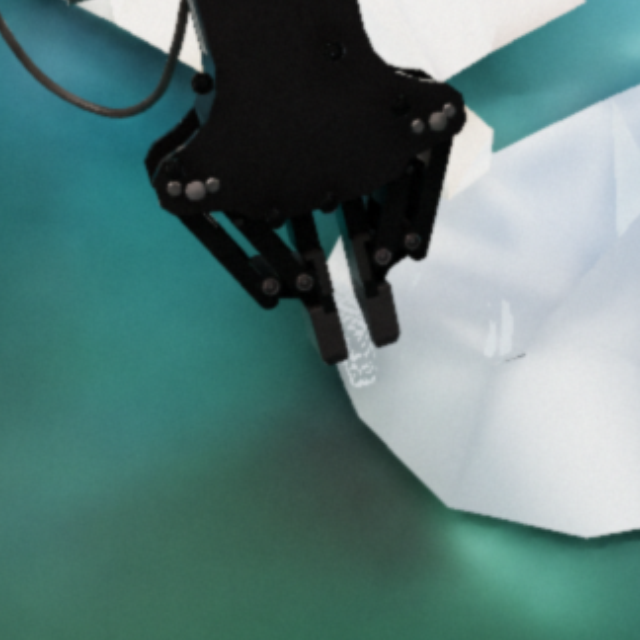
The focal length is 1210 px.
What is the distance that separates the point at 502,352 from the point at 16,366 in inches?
6.03

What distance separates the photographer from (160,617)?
0.359 meters

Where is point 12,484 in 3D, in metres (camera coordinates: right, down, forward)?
(-0.091, 0.049, 0.376)

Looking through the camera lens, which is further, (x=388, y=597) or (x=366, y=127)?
(x=388, y=597)

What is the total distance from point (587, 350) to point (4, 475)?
0.602 ft

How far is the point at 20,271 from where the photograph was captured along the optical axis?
40.7 centimetres

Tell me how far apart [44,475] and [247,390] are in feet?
0.215

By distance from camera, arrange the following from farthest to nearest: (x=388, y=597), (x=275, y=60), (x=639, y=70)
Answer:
(x=639, y=70) → (x=388, y=597) → (x=275, y=60)

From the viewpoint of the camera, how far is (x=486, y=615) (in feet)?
1.170

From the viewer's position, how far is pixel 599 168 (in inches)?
16.31

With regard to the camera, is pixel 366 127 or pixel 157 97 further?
pixel 157 97

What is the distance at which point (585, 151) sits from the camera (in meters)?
0.417

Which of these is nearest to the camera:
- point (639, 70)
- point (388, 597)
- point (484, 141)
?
point (388, 597)

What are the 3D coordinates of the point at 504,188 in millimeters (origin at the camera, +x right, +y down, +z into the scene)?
(63, -45, 411)

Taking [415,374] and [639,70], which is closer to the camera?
[415,374]

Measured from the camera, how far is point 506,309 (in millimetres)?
393

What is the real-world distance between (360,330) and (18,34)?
18.0cm

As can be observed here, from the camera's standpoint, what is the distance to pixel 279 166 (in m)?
0.336

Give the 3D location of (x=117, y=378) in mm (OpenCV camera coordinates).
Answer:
(-63, 18, 391)

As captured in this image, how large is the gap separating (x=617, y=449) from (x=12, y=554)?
0.183 m

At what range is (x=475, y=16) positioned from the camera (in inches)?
16.56

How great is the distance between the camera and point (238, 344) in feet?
1.296

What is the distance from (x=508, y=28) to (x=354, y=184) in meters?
0.112
